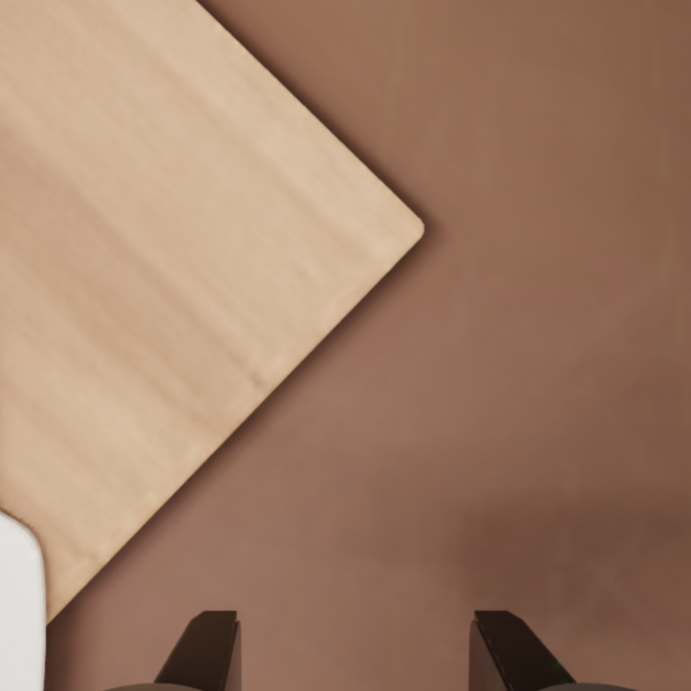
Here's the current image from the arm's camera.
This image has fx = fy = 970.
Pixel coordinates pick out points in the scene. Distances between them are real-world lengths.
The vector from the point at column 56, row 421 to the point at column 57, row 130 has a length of 6.8cm.
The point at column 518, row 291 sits 24.7cm from the camera.
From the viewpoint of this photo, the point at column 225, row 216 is 22.8cm away.
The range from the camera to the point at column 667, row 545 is 24.9cm.
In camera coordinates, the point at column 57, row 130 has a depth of 22.6cm.
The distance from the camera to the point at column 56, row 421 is 22.7cm.
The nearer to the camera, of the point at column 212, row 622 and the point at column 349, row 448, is the point at column 212, row 622.
